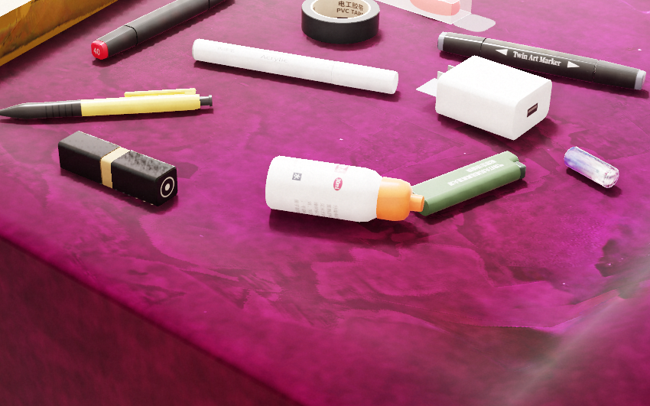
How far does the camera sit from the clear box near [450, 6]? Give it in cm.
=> 92.3
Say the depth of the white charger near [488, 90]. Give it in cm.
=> 77.3
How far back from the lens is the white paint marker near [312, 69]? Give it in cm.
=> 83.4
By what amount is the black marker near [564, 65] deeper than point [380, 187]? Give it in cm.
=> 17.1
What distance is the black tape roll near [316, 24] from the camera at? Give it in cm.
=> 89.2
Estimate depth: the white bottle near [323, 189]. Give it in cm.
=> 67.6
